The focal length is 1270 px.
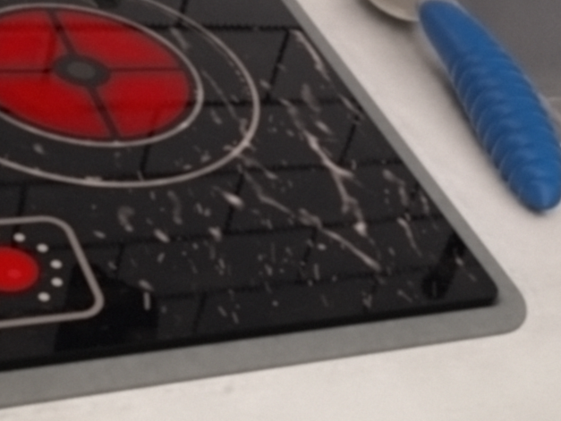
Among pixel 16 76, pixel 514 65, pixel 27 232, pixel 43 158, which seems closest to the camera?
pixel 27 232

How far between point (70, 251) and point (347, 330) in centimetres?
6.4

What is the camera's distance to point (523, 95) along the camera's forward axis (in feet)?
1.184

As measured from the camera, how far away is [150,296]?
0.903 ft

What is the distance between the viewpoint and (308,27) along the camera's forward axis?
1.284 feet

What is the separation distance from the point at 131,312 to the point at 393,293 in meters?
0.064

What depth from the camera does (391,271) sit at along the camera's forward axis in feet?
0.998

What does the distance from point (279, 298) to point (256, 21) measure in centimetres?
12.2

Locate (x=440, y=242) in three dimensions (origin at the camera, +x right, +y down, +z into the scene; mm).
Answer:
(40, 8, 319)

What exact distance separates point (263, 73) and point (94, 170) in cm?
7.3

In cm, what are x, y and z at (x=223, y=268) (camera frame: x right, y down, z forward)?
(-1.3, 1.3, 28.9)

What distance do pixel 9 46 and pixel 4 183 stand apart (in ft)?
0.191

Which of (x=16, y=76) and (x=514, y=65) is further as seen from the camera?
(x=514, y=65)

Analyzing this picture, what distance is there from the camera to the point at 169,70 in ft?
1.139

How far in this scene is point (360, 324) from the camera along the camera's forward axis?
29.0 cm

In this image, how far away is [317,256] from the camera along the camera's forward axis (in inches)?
11.86

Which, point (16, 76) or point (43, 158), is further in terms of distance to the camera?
point (16, 76)

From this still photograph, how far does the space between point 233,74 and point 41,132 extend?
0.215ft

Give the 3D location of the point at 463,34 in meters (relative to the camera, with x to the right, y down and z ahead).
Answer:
(0.054, -0.052, 0.376)

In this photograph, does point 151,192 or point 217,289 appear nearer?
point 217,289

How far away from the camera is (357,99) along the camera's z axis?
362mm

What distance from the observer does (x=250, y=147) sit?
12.95 inches

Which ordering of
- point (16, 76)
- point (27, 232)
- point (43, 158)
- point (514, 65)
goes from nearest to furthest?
1. point (27, 232)
2. point (43, 158)
3. point (16, 76)
4. point (514, 65)
